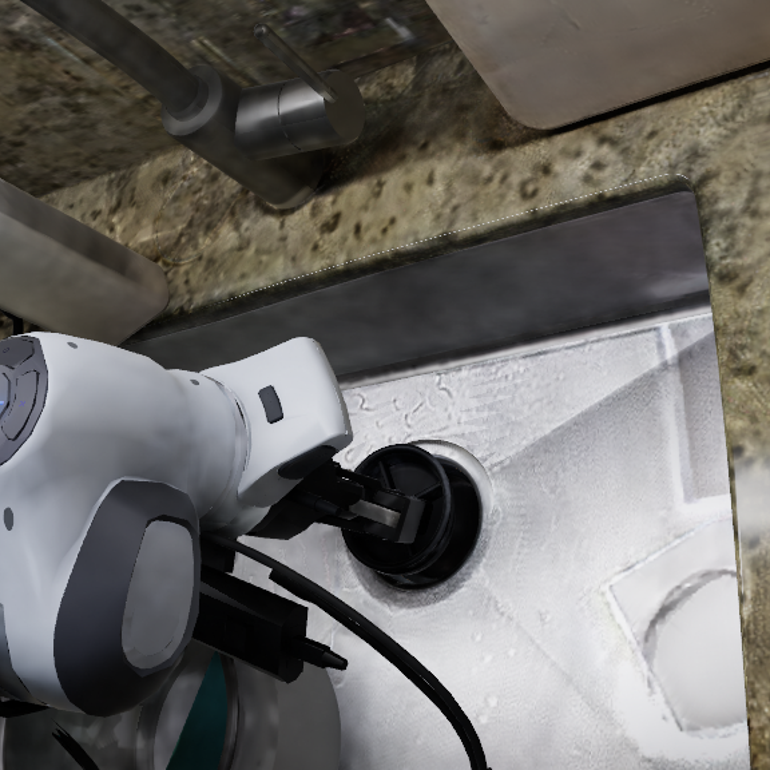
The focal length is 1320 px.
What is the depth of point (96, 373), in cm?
61.0
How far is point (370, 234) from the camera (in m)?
0.794
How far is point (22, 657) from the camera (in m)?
0.607
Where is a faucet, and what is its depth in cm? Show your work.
Position in the image: (280, 158)
Endpoints: (200, 65), (321, 148)
Apparent size = sqrt((321 - 200)^2 + (148 - 65)^2) = 147 px
Actual size ≈ 8.9 cm
Distance = focal length * actual size / apparent size = 1320 * 8.9 / 147 = 79.9 cm
